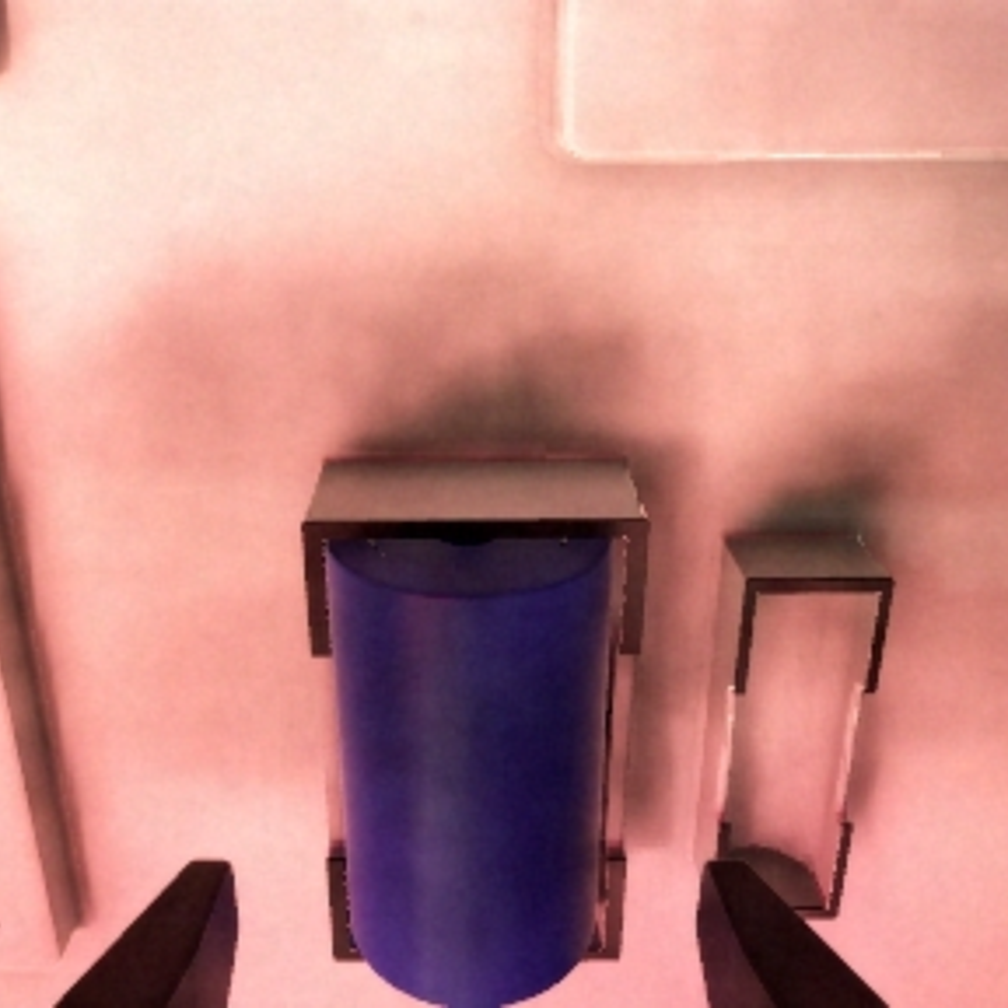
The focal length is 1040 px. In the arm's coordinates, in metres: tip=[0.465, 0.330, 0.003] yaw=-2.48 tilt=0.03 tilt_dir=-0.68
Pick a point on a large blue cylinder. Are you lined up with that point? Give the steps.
Large blue cylinder: pixel (456, 712)
Going straight down, the gripper lands at: (467, 845)
Offset right in the image ≈ -0.001 m
Offset up in the image ≈ 0.018 m
Image right, in the arm's axes = (cos(yaw), sin(yaw)) = (cos(-2.48), sin(-2.48)) = (-0.789, -0.614)
Image up, in the arm's axes = (-sin(yaw), cos(yaw)) = (0.614, -0.789)
Move = offset right · image right + offset up · image up = -0.001 · (-0.789, -0.614) + 0.018 · (0.614, -0.789) = (0.012, -0.014) m
Target = tip + move = (0.465, 0.330) + (0.012, -0.014) = (0.477, 0.316) m
Length of the move = √(0.012² + (-0.014)²) = 0.018 m
Lined up (within 0.02 m)? 0.018 < 0.02, so yes
